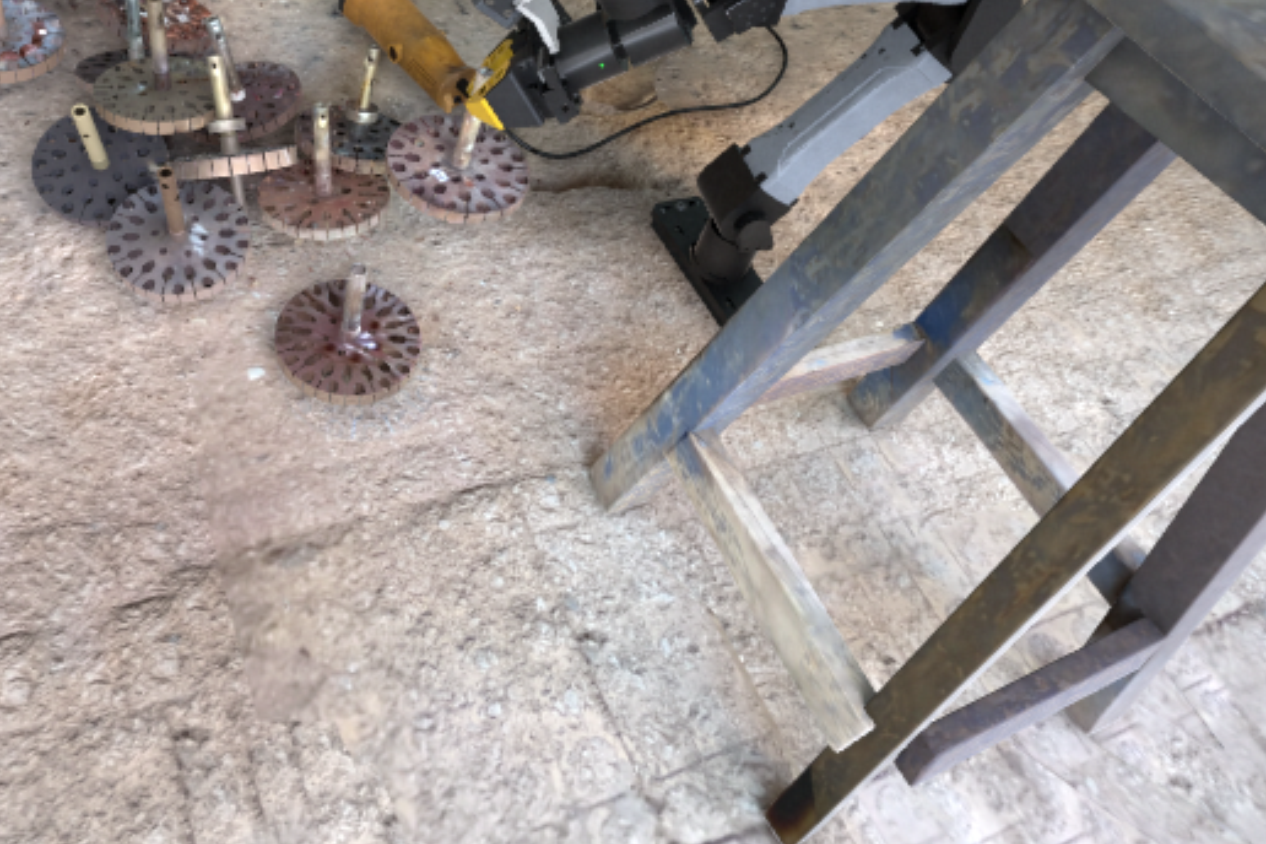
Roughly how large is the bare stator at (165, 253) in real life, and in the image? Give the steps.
Actual size ≈ 14.2 cm
Opposite edges: (130, 289), (228, 191)
Size in pixels = √((228 − 130)² + (289 − 191)²) = 139 px
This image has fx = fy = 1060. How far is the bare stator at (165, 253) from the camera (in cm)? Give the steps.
Depth = focal length × actual size ÷ size in pixels = 1060 × 14.2 ÷ 139 = 108.3 cm
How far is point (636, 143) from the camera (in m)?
1.32
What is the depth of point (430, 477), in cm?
95.6
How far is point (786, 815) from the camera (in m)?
0.79
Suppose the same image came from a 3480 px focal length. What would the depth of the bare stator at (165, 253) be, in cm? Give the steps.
Depth = focal length × actual size ÷ size in pixels = 3480 × 14.2 ÷ 139 = 355.5 cm
